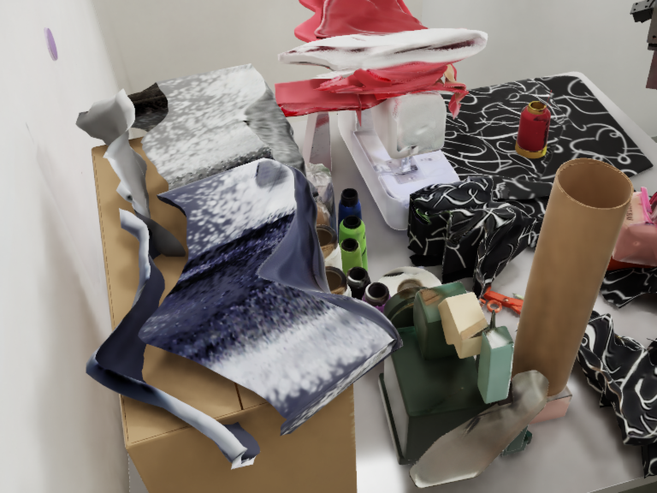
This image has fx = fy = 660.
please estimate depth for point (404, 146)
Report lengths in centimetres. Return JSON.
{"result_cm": 102.2}
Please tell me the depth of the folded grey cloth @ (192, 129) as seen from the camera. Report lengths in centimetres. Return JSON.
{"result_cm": 69.8}
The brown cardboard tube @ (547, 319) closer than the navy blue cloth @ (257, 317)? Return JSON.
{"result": false}
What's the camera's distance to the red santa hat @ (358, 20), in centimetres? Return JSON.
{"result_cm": 102.4}
